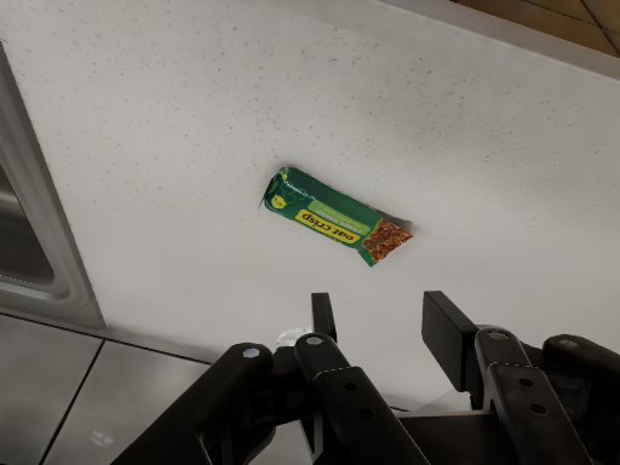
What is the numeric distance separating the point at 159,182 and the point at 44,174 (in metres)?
0.114

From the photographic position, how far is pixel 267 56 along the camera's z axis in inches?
10.25

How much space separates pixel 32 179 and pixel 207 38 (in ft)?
0.819

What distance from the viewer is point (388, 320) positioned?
1.625 feet

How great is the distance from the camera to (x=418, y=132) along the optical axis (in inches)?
11.27

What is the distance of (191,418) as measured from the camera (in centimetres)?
8.6

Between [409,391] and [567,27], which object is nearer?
[567,27]

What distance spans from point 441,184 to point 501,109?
0.240 feet

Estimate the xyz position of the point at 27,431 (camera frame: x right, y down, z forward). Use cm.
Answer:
(-40.9, 28.8, 58.3)

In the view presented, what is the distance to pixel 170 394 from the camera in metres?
0.657

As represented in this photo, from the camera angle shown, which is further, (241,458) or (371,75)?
(371,75)

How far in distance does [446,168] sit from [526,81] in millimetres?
80

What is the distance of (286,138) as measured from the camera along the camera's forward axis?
0.308 meters

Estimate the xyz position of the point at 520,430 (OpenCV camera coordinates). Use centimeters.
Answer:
(3.9, 3.7, 7.6)

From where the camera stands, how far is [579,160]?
28.3cm

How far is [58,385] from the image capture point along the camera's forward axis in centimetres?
62.8

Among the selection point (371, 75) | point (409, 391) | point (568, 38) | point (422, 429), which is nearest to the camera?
point (422, 429)

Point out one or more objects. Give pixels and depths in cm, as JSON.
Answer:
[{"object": "green snack bar", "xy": [319, 208], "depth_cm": 32.8}]
